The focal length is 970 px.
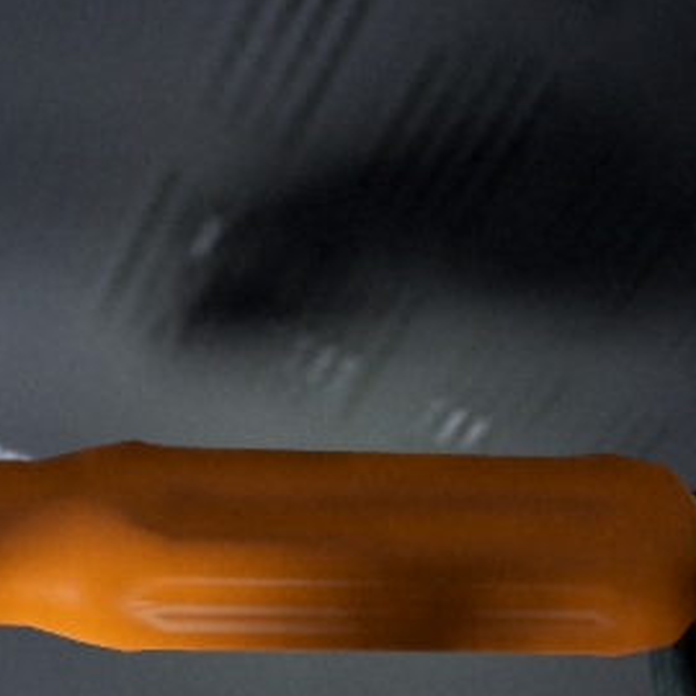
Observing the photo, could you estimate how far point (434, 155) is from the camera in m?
0.116

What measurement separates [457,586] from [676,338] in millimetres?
62

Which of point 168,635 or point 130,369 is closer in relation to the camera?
point 168,635

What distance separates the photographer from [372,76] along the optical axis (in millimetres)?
112

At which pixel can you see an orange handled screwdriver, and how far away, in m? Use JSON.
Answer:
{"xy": [424, 550], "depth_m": 0.083}

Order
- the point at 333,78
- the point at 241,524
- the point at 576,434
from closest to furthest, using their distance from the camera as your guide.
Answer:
1. the point at 241,524
2. the point at 333,78
3. the point at 576,434

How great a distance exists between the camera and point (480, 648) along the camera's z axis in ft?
0.287

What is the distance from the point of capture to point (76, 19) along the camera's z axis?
0.106m

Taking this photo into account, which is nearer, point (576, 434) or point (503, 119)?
point (503, 119)

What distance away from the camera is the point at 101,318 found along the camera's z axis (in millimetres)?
121

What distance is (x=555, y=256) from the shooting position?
0.124 m

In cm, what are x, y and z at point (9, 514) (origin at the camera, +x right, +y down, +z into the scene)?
(-2.9, 1.4, 8.2)

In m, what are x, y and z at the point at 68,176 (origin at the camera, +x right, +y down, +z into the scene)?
(-0.033, -0.020, 0.113)

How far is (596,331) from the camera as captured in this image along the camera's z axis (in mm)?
129

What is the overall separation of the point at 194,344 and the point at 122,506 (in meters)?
0.045

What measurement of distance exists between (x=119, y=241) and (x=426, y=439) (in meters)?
0.049

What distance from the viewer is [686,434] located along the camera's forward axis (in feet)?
0.452

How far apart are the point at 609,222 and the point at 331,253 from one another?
35mm
